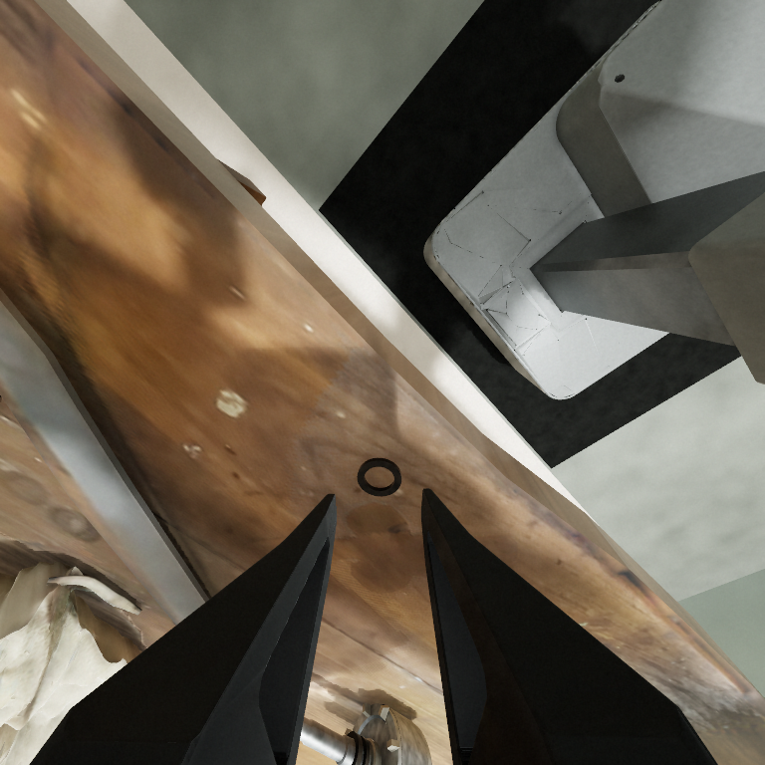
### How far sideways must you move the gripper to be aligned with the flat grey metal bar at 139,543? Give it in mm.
Just about 125mm left.

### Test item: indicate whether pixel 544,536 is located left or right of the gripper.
Pretty sure it's right.

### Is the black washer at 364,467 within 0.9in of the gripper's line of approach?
Yep

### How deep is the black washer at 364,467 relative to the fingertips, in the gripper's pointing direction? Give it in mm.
13mm along the approach axis.

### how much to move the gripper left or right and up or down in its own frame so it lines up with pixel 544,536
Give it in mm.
You'd move 79mm right and 31mm down.

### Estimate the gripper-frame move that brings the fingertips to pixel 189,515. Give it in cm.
The gripper should go 9.8cm left, 2.9cm down and 2.0cm forward.

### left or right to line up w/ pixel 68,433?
My answer: left.

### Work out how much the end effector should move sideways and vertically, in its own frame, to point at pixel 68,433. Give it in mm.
It's 133mm left and 22mm up.

